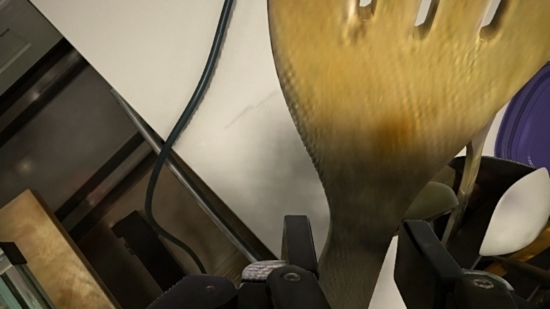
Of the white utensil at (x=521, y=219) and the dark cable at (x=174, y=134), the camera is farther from the dark cable.
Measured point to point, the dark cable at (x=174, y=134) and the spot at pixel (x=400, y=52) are 48.4 centimeters apart.
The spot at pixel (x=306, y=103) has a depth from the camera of 11.5 centimeters.
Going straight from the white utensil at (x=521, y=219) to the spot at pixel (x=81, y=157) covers 135.6 centimeters.
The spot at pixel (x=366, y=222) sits 15.1 centimeters from the camera.
